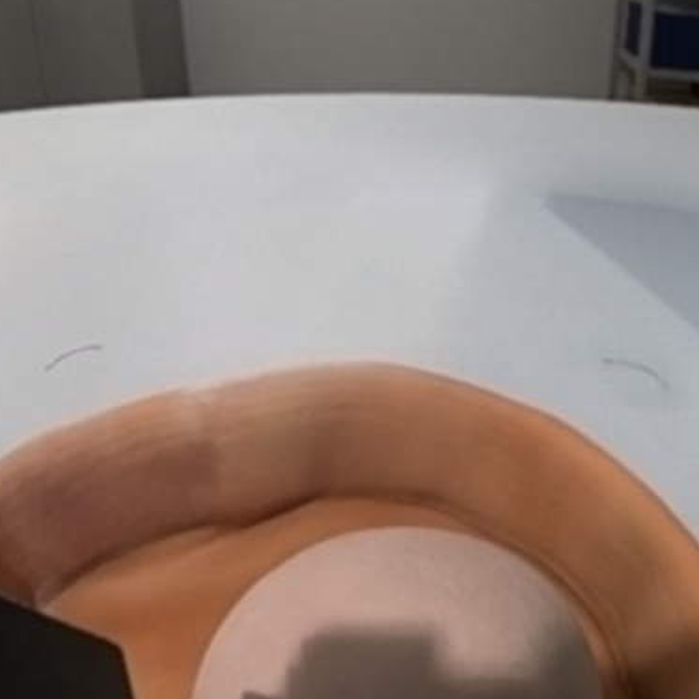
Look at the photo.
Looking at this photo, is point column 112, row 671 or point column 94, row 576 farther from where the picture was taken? point column 94, row 576
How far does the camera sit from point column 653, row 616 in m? 0.152
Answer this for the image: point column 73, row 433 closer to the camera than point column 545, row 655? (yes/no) no
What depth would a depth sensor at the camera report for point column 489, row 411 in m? 0.201
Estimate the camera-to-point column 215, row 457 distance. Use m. 0.220
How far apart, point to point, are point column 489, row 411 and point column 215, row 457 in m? 0.094
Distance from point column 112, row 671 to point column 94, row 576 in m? 0.154
